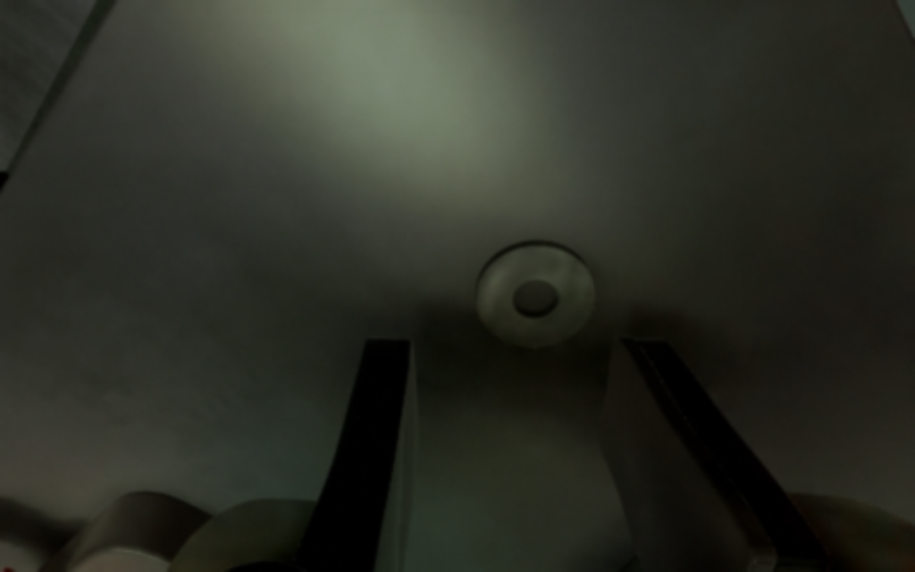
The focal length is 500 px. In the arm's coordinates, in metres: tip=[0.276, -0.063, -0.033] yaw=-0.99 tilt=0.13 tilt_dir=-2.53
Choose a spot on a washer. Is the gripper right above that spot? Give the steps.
Washer: pixel (503, 310)
Going straight down, the gripper lands at: (506, 343)
Offset right in the picture ~ -0.001 m
Offset up in the picture ~ 0.009 m
Picture right, in the arm's axes = (cos(yaw), sin(yaw)) = (cos(-0.99), sin(-0.99)) = (0.549, -0.836)
Picture up, in the arm's axes = (-sin(yaw), cos(yaw)) = (0.836, 0.549)
Move = offset right * picture right + offset up * picture up = -0.001 * (0.549, -0.836) + 0.009 * (0.836, 0.549) = (0.007, 0.006) m
Goal = tip + move = (0.276, -0.063) + (0.007, 0.006) = (0.283, -0.057) m
Length of the move = sqrt(0.007**2 + 0.006**2) = 0.009 m
Lined up (within 0.02 m)? 0.009 < 0.02, so yes
